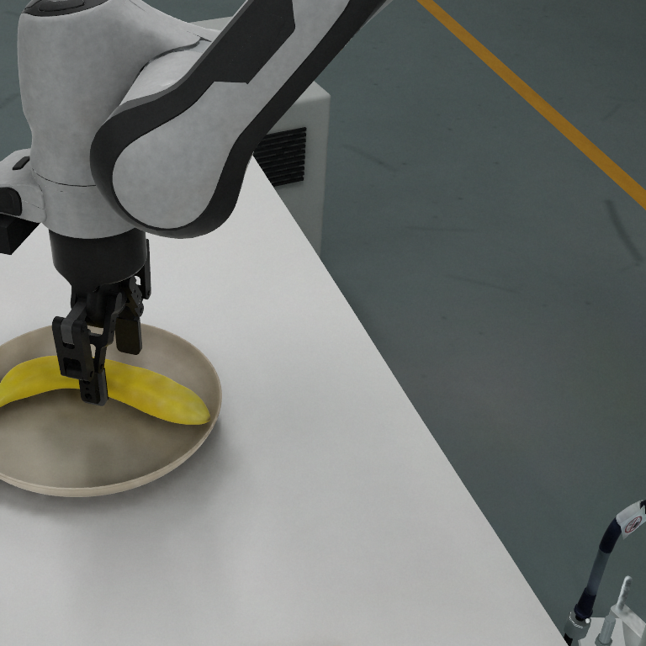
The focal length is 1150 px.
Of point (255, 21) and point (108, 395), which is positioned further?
point (108, 395)

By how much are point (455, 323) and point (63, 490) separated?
169.5cm

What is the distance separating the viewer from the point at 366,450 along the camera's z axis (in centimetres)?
98.2

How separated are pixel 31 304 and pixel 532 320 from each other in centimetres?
158.8

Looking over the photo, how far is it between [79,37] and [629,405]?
1761mm

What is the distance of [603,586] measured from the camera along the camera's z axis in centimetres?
192.5

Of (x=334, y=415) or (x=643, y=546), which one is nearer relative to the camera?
(x=334, y=415)

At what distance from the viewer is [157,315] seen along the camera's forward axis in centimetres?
112.1

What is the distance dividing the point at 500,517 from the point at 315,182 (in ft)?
2.778

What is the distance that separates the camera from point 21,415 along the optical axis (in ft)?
3.238

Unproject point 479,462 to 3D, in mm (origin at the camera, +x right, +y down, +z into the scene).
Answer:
(292, 260, 2154)

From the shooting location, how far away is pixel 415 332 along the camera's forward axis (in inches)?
97.22

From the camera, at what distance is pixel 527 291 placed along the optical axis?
2619 mm

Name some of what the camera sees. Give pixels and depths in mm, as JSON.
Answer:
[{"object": "yellow banana", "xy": [150, 390], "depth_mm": 975}]

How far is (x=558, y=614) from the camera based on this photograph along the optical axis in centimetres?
187.3

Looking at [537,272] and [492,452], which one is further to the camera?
[537,272]

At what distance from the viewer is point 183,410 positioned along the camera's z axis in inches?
37.92

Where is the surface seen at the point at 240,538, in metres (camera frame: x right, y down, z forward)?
(-0.064, 0.168, 0.894)
